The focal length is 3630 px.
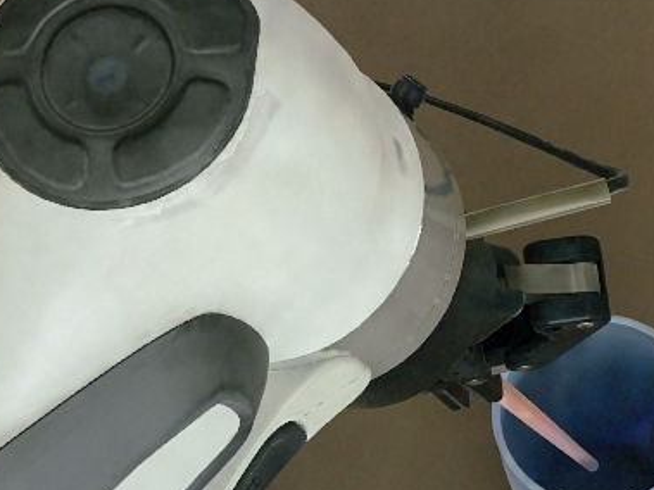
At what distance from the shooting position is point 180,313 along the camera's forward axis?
89.5 centimetres

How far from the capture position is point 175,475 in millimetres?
926

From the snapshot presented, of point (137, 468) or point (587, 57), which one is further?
point (587, 57)

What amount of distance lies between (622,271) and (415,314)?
0.51 metres

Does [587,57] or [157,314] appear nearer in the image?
[157,314]

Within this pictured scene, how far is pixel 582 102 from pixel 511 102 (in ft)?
0.10

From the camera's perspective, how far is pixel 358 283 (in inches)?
37.60

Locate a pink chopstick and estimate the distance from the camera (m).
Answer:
(535, 418), 1.270 m

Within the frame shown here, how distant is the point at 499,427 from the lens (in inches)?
53.04

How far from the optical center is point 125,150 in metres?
0.86

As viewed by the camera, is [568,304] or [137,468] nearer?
[137,468]

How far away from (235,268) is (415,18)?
0.67m

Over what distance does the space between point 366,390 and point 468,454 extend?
421mm

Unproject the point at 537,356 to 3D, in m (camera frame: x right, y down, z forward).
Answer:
(0.065, 0.035, 1.127)

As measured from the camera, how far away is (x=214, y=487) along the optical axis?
99.3 cm

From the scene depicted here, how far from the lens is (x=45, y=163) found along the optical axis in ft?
2.82

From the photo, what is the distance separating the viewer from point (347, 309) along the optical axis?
95.9 centimetres

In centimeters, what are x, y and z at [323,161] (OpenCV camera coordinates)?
(-0.1, -2.1, 89.3)
